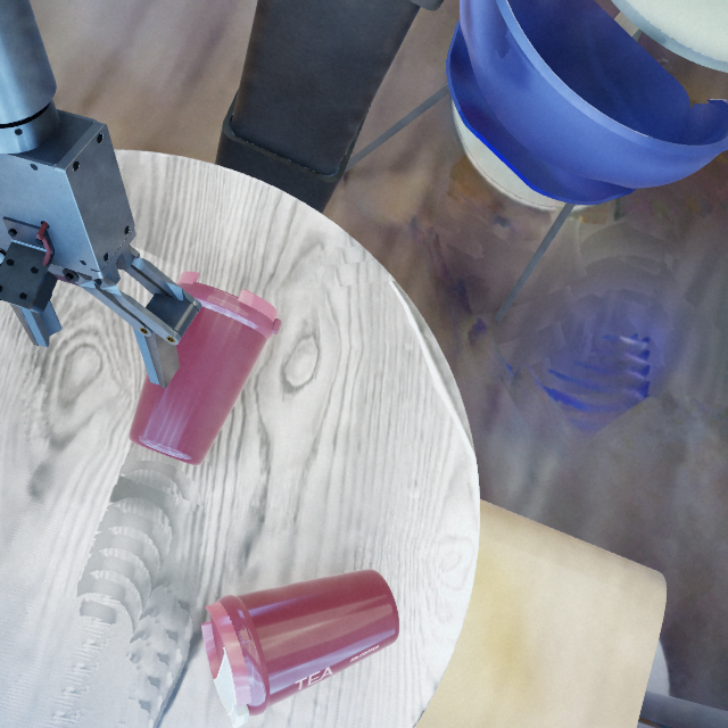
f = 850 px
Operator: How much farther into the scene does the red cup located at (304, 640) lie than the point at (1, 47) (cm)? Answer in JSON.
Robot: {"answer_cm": 23.0}
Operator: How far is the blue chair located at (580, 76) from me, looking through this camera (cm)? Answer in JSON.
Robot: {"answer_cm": 168.5}
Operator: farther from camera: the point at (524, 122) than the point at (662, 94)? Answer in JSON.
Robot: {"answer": false}
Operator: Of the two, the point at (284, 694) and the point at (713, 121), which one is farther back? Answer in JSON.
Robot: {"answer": "point at (713, 121)"}
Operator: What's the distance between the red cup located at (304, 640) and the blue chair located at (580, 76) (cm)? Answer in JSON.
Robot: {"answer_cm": 140.1}
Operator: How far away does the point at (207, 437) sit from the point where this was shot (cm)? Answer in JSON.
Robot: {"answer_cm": 65.1}
